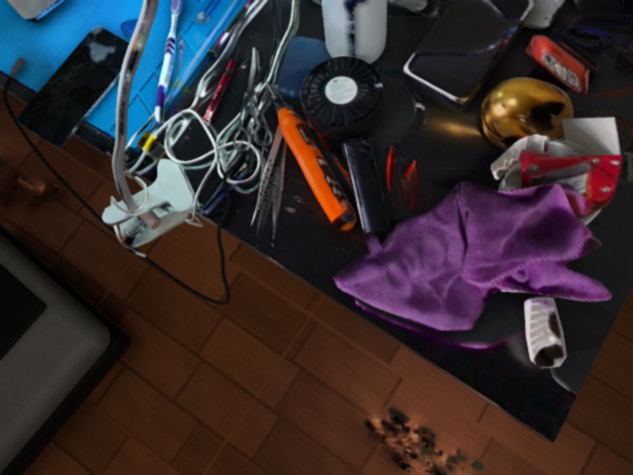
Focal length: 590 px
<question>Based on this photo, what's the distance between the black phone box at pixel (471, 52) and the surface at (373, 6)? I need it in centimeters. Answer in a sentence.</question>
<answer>My estimate is 13.2 cm.</answer>
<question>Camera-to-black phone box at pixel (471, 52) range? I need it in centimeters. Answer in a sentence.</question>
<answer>It's roughly 67.1 cm from the lens.</answer>
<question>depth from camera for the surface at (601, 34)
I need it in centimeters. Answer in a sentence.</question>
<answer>That's 68.6 cm.</answer>
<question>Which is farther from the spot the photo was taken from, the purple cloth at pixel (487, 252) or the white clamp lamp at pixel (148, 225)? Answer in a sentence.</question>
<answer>The white clamp lamp is the more distant one.</answer>
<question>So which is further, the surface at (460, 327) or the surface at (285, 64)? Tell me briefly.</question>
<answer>The surface at (285, 64), by depth.</answer>
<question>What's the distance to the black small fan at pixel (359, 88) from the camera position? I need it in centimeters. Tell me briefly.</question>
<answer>Looks like 66.3 cm.</answer>
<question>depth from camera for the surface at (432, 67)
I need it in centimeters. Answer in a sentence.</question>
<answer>It's roughly 67.1 cm from the lens.</answer>
